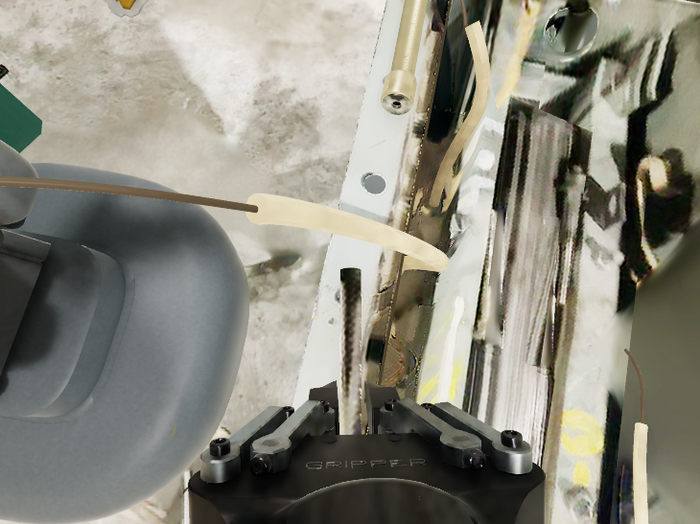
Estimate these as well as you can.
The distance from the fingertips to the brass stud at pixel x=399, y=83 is 19.5 centimeters.
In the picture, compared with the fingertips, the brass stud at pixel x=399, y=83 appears higher.
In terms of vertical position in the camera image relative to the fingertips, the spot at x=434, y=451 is further down.
